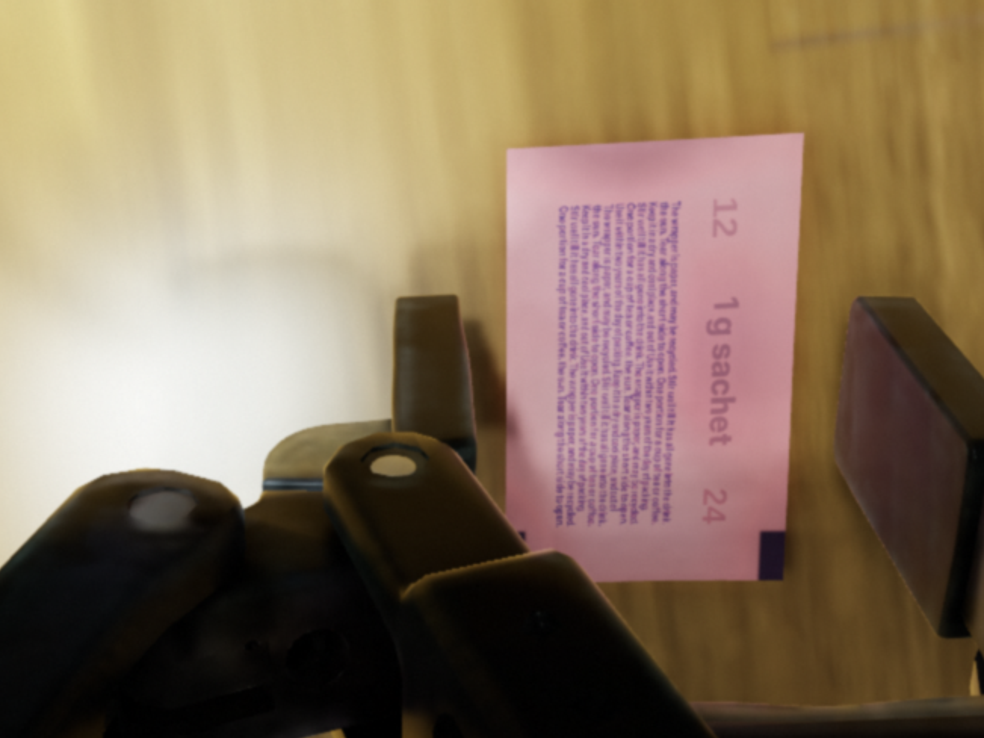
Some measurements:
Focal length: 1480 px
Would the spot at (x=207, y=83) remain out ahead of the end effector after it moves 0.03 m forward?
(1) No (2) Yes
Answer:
1
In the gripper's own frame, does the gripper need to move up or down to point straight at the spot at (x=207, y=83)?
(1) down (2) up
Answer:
2
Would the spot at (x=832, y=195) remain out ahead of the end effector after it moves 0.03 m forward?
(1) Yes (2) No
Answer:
2
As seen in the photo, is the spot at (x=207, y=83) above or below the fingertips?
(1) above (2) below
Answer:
1
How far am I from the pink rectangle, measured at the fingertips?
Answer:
0.013 m
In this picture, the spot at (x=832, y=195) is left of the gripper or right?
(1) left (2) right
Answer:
2
